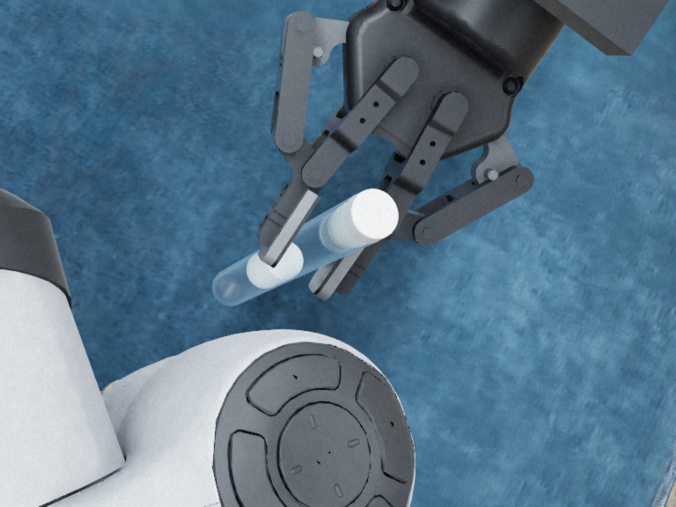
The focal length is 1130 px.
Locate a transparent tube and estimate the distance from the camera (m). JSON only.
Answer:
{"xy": [235, 285], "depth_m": 0.581}

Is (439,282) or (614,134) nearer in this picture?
(439,282)

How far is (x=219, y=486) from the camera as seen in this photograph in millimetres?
312

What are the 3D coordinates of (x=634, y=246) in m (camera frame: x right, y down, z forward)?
(0.235, -0.005, 0.893)

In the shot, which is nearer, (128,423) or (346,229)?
(128,423)

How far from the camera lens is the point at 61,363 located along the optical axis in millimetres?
347

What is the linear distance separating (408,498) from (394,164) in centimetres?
19.5

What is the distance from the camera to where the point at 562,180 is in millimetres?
880

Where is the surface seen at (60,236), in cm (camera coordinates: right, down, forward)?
(-17.9, -1.1, 72.6)

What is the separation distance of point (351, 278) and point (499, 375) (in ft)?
1.160

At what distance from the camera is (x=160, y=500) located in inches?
12.46

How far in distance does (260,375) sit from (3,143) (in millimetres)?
452

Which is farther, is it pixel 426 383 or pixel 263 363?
pixel 426 383

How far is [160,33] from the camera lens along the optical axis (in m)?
0.778

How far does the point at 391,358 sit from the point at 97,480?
0.455 metres

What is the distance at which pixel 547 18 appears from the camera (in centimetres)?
46.9

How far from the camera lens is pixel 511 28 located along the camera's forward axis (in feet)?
1.515

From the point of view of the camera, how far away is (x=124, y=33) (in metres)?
0.768
